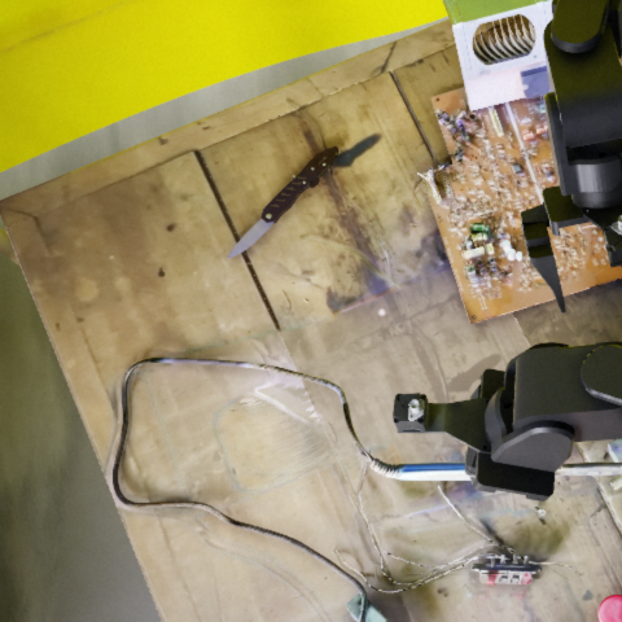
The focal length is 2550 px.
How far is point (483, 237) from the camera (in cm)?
229.0
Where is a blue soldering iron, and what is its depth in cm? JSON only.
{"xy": [459, 473], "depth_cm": 213.8}
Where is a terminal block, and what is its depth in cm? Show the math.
Location: (491, 568)
Edge pixels: (471, 569), (541, 569)
Span in the image = 541 - 471 = 70 px
Physical span ≈ 5.9 cm
Depth = focal length * physical span / span in the image = 2550 * 5.9 / 70 = 214.9 cm
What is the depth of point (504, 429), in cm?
200.1
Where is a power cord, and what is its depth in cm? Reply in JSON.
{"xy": [183, 504], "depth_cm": 220.6}
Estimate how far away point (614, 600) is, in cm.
212.1
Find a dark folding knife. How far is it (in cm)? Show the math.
Location: (287, 196)
Edge pixels: (236, 244), (338, 149)
Span in the image = sqrt((338 - 236)^2 + (244 - 149)^2) = 139 px
Physical span ≈ 13.1 cm
Depth = focal length * physical span / span in the image = 2550 * 13.1 / 139 = 240.3 cm
